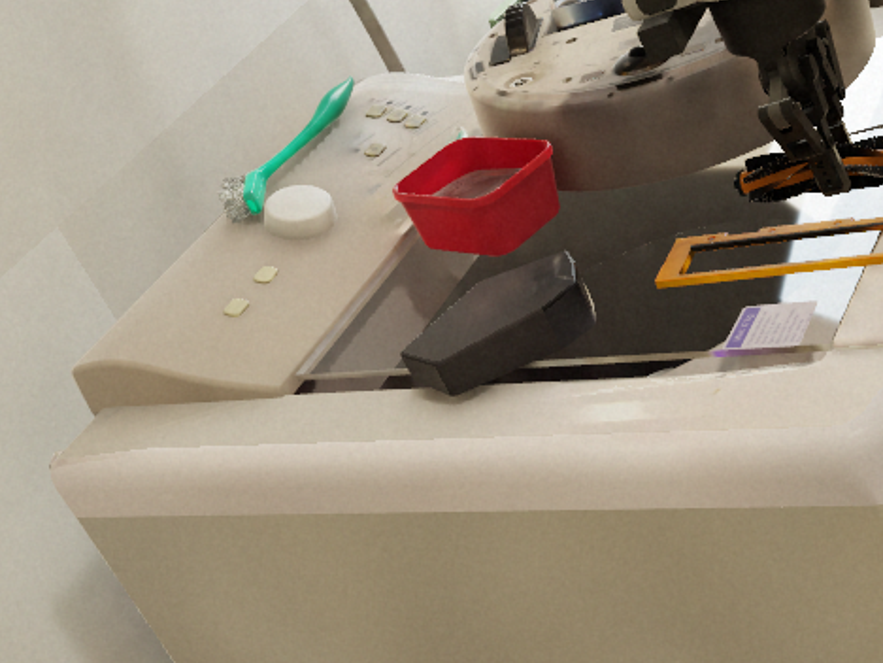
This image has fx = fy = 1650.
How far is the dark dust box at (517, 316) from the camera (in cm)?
118.2
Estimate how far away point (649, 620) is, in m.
1.144
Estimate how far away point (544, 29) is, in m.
1.461
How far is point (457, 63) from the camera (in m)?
2.078
